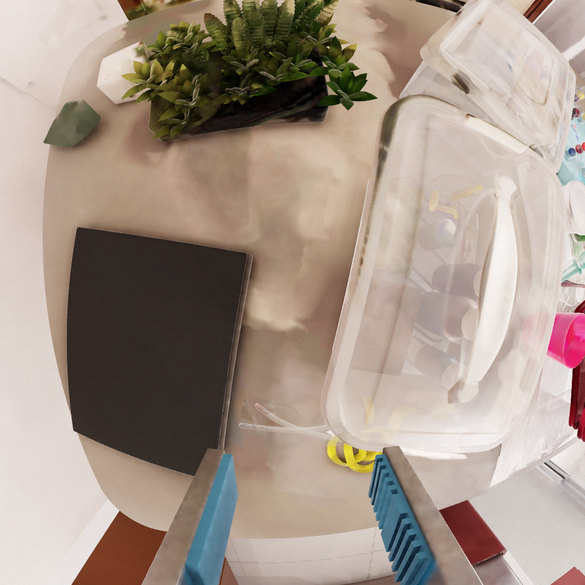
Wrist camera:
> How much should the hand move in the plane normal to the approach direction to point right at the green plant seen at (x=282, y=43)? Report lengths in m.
0.014 m to the left and 0.288 m up, then it's aligned.
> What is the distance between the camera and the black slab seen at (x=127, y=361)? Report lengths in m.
About 0.266 m from the camera.
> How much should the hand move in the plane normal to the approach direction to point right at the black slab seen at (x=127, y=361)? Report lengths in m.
The in-plane displacement from the gripper axis to the black slab seen at (x=127, y=361) amounts to 0.182 m to the left and 0.028 m down.
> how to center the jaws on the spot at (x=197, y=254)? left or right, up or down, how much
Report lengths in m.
Move 0.094 m to the left and 0.083 m up to align with the spot at (x=197, y=254).
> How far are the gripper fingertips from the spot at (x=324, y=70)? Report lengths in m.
The gap is 0.280 m.
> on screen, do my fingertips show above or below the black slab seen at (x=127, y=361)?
In the image, the fingertips are below the black slab seen at (x=127, y=361).
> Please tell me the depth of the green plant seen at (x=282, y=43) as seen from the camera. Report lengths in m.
Looks like 0.198 m.
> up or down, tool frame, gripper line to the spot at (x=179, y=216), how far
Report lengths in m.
Jog 0.125 m up.
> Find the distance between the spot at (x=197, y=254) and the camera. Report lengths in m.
It's roughly 0.260 m from the lens.
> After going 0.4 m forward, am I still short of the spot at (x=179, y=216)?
no
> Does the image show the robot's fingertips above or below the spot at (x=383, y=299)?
In the image, the robot's fingertips are below the spot at (x=383, y=299).
